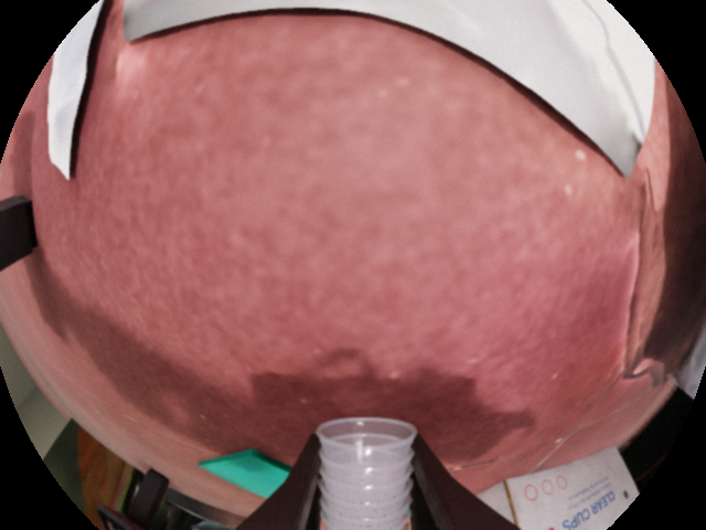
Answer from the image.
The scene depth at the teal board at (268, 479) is 15.5 cm.
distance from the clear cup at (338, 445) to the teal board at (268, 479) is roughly 16.6 cm
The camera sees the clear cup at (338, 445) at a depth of 7.1 cm.
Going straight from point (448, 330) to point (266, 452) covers 15.6 cm.
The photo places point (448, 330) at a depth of 8.7 cm.
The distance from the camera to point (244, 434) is 13.0 cm.
